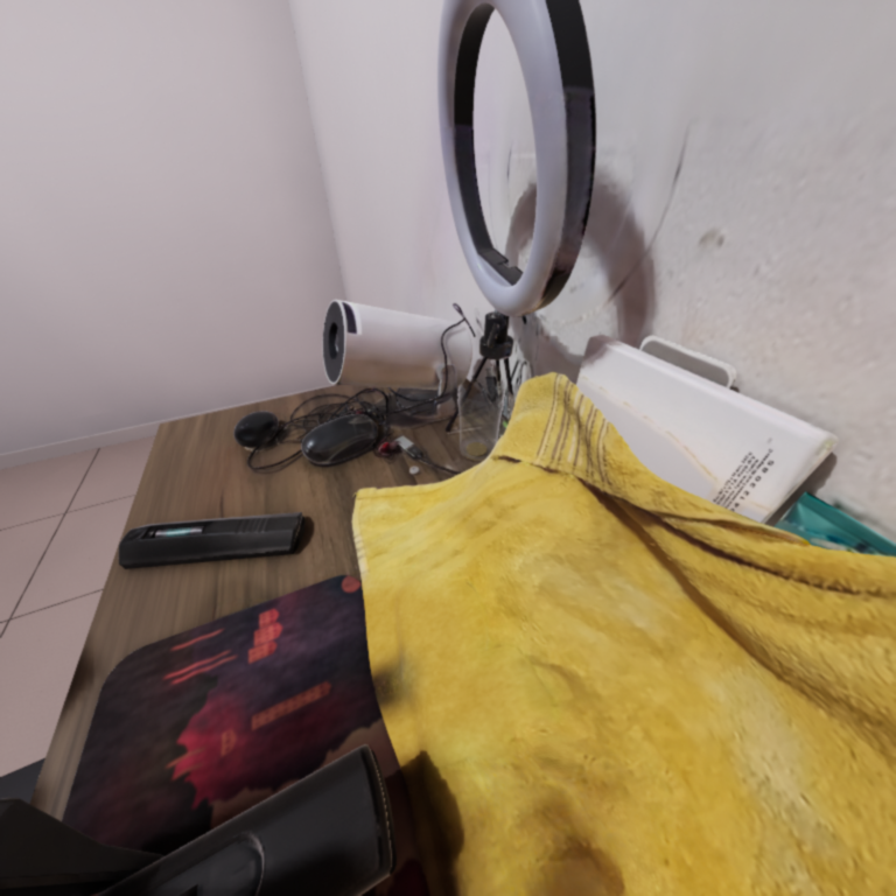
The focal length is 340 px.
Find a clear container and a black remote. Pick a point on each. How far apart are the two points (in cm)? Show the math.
Clear container: at (480, 398), depth ≈ 42.7 cm
Black remote: at (252, 544), depth ≈ 32.3 cm
Gap across the image ≈ 27.2 cm
Depth gap = 42.7 - 32.3 = 10.4 cm
Total distance = √(gap across the image² + depth gap²) = √(27.2² + 10.4²) = 29.1 cm
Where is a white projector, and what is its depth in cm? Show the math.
Location: (420, 368)
Opposite edges: (323, 339), (444, 362)
Size in the image = √((444 - 323)² + (362 - 339)²) = 123 px
Real size ≈ 15.6 cm
Depth = focal length × real size / size in the image = 340 × 15.6 / 123 = 43.1 cm
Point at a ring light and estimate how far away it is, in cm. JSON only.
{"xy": [558, 33], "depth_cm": 16.2}
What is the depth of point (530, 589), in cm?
23.5
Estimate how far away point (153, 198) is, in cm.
124.0
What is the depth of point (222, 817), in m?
0.20
